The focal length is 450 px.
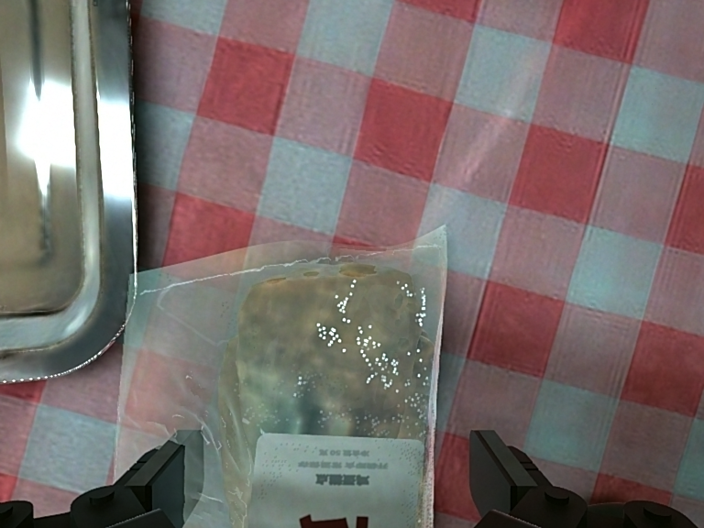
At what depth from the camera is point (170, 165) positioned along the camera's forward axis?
16.9 centimetres

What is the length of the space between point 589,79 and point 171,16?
157 mm

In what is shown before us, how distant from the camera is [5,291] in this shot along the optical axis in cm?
17.0

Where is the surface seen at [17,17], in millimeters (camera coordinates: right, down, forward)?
(-123, -91, 166)

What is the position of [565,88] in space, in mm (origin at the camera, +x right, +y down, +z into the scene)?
(79, -65, 168)

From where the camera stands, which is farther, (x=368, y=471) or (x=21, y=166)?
(x=21, y=166)

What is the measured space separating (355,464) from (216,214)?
10.3 cm

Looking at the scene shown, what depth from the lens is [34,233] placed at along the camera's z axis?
0.17m

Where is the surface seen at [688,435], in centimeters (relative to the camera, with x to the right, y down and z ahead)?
(12.9, 6.6, 17.2)

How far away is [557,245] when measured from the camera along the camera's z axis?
0.557ft

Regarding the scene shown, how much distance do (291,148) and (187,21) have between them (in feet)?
0.20

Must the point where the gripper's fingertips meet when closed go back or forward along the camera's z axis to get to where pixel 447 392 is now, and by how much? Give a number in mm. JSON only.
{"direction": "forward", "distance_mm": 21}

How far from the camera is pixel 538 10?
16.7 centimetres

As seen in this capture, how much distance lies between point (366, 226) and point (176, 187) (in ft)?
0.24

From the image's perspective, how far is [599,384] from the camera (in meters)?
0.17

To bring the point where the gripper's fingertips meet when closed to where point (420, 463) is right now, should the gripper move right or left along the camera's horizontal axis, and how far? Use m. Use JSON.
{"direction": "right", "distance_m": 0.023}

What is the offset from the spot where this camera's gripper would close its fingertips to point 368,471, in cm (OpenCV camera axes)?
(0.9, -0.9, -3.5)

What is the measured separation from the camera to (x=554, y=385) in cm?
17.2

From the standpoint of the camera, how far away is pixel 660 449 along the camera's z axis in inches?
6.79

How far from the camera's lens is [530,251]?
0.558 ft

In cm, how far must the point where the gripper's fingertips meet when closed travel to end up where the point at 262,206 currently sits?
9.1

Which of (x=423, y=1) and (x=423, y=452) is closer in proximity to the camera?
(x=423, y=452)

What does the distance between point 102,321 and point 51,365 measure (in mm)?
23

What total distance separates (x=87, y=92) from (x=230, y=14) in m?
0.06
